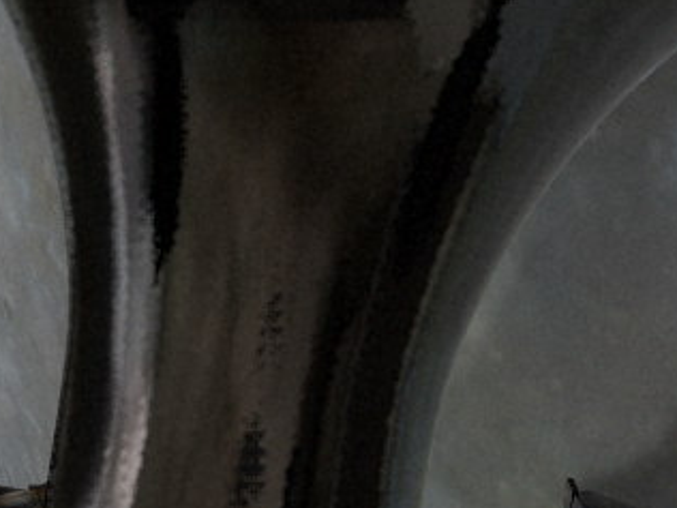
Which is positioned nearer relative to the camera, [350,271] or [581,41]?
[581,41]

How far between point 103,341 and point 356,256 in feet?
0.14

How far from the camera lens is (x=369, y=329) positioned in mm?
109

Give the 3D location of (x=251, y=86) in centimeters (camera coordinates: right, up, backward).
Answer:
(-0.8, 1.6, -7.9)

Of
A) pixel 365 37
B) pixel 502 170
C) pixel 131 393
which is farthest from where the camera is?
pixel 131 393

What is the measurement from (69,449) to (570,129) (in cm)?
9.5

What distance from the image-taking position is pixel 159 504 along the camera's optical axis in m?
0.13

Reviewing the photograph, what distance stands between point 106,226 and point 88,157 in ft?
0.03

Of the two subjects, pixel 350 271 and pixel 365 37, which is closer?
pixel 365 37

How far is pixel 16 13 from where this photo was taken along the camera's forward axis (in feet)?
0.30

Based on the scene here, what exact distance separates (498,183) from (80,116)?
4.8 cm

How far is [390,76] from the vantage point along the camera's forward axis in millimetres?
76

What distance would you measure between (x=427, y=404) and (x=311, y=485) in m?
0.02

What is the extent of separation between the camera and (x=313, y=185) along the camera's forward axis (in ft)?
0.29

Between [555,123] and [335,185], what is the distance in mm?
24

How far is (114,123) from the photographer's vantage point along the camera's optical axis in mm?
91

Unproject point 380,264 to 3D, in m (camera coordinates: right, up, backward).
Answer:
(0.005, -0.001, -0.100)

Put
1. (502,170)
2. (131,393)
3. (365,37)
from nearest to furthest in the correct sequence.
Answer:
1. (365,37)
2. (502,170)
3. (131,393)

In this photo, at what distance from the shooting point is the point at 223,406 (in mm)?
115

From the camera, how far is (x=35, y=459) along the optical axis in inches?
31.56

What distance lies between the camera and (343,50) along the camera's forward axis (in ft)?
0.24

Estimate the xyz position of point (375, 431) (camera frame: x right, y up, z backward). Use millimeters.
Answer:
(5, -26, -124)

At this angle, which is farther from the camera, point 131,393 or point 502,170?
point 131,393
